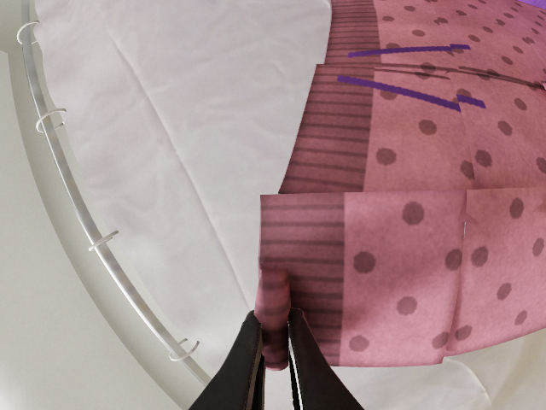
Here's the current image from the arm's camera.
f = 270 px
What depth does the camera see the spot at pixel 161,319 at? Roughly is fine. Tell me briefly.
=> Roughly 150 centimeters from the viewpoint.
Tell me how far into the scene the spot at pixel 95,272 sits, measured from the camera. Roughly is fine. Tell me briefly.
=> Roughly 146 centimeters from the viewpoint.
Estimate depth: the spot at pixel 193,205. Roughly is fine. Answer in a sentence.
=> Its depth is about 26 centimeters.
I need to know: is the spot at pixel 407,191 over 3.9 centimeters from the camera?
=> yes
Which lies at a shorter distance from the camera: the spot at pixel 103,10 or the spot at pixel 345,135? Answer in a sentence.
=> I'd say the spot at pixel 345,135.
What is the direct line distance between the spot at pixel 345,135 and the spot at pixel 193,205? Roughly is fine. Tell me briefly.
=> Best guess: 19 centimeters.
